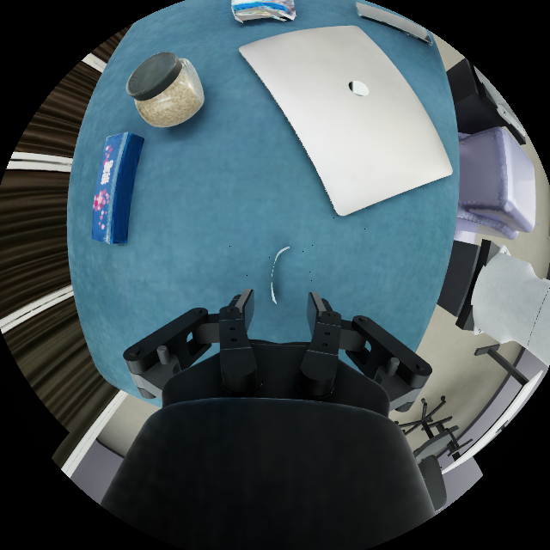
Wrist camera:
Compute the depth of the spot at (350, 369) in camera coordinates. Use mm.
69 millimeters
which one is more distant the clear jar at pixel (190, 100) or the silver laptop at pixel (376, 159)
the silver laptop
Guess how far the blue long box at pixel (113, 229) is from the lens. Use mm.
208 millimeters
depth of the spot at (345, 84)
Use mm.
162 millimeters
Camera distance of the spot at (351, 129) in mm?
183 millimeters
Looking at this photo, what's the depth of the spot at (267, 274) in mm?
249 millimeters
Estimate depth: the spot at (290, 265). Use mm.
245 millimeters
